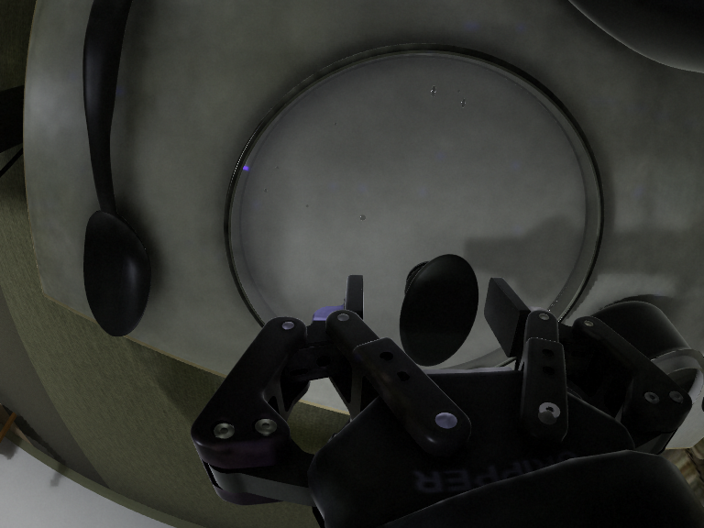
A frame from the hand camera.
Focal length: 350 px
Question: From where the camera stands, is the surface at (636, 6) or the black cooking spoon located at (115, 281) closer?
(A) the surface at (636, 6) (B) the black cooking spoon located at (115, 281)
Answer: (A)

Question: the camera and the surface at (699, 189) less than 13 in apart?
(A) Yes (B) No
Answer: (A)

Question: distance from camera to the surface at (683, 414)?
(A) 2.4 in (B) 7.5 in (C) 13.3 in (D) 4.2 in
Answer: (A)

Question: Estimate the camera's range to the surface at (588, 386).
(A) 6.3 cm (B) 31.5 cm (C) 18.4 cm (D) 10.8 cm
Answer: (D)

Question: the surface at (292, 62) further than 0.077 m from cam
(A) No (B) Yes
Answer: (B)

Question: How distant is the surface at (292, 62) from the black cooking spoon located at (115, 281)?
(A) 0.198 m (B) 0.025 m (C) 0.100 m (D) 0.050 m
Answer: (A)

